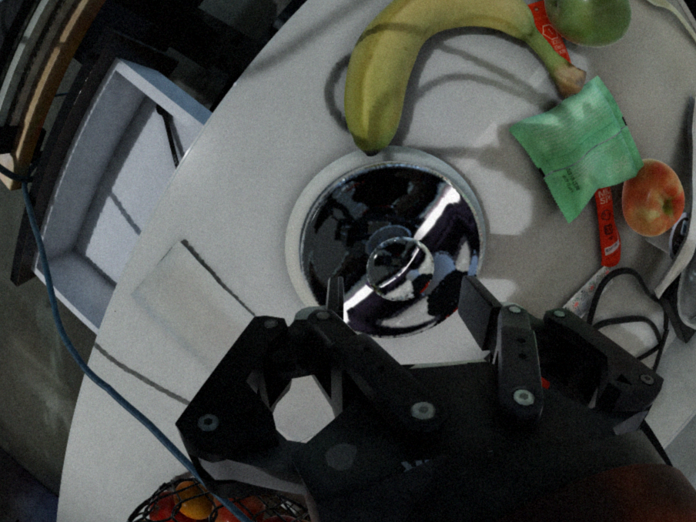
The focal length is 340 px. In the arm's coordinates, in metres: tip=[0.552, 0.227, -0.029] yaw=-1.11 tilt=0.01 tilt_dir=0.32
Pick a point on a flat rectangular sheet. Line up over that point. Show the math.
Flat rectangular sheet: pixel (183, 299)
Spot straight below the gripper: (392, 268)
Offset right in the image ~ -0.168 m
Offset up in the image ~ -0.051 m
Image right, in the arm's axes = (cos(yaw), sin(yaw)) = (cos(-1.11), sin(-1.11)) = (0.445, -0.896)
Image up, in the arm's axes = (-sin(yaw), cos(yaw)) = (0.896, 0.445)
Move = offset right * image right + offset up * image up = -0.168 * (0.445, -0.896) + (-0.051) * (0.896, 0.445) = (-0.120, 0.128) m
New position = tip + move = (0.552, 0.227) + (-0.120, 0.128) = (0.432, 0.355) m
Length of the move = sqrt((-0.120)**2 + 0.128**2) = 0.175 m
Lined up before the move (within 0.02 m)? 0.175 >= 0.02, so no
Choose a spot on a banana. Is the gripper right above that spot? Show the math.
Banana: pixel (429, 5)
Spot straight below the gripper: (392, 268)
Offset right in the image ~ 0.024 m
Offset up in the image ~ 0.171 m
Image right, in the arm's axes = (cos(yaw), sin(yaw)) = (cos(-1.11), sin(-1.11)) = (0.445, -0.896)
Image up, in the arm's axes = (-sin(yaw), cos(yaw)) = (0.896, 0.445)
Move = offset right * image right + offset up * image up = 0.024 * (0.445, -0.896) + 0.171 * (0.896, 0.445) = (0.164, 0.055) m
New position = tip + move = (0.552, 0.227) + (0.164, 0.055) = (0.716, 0.282) m
Length of the move = sqrt(0.164**2 + 0.055**2) = 0.173 m
Lined up (within 0.02 m)? 0.173 >= 0.02, so no
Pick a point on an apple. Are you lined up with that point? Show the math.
Apple: pixel (654, 196)
Spot straight below the gripper: (392, 268)
Offset right in the image ~ 0.223 m
Offset up in the image ~ 0.058 m
Image right, in the arm's axes = (cos(yaw), sin(yaw)) = (cos(-1.11), sin(-1.11)) = (0.445, -0.896)
Image up, in the arm's axes = (-sin(yaw), cos(yaw)) = (0.896, 0.445)
Move = offset right * image right + offset up * image up = 0.223 * (0.445, -0.896) + 0.058 * (0.896, 0.445) = (0.151, -0.174) m
New position = tip + move = (0.552, 0.227) + (0.151, -0.174) = (0.703, 0.053) m
Length of the move = sqrt(0.151**2 + (-0.174)**2) = 0.230 m
Lined up (within 0.02 m)? 0.230 >= 0.02, so no
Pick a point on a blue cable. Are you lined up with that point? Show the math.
Blue cable: pixel (123, 404)
Spot straight below the gripper: (392, 268)
Offset right in the image ~ -0.245 m
Offset up in the image ~ -0.151 m
Image right, in the arm's axes = (cos(yaw), sin(yaw)) = (cos(-1.11), sin(-1.11)) = (0.445, -0.896)
Image up, in the arm's axes = (-sin(yaw), cos(yaw)) = (0.896, 0.445)
Move = offset right * image right + offset up * image up = -0.245 * (0.445, -0.896) + (-0.151) * (0.896, 0.445) = (-0.244, 0.152) m
New position = tip + move = (0.552, 0.227) + (-0.244, 0.152) = (0.308, 0.379) m
Length of the move = sqrt((-0.244)**2 + 0.152**2) = 0.287 m
Lined up (within 0.02 m)? 0.287 >= 0.02, so no
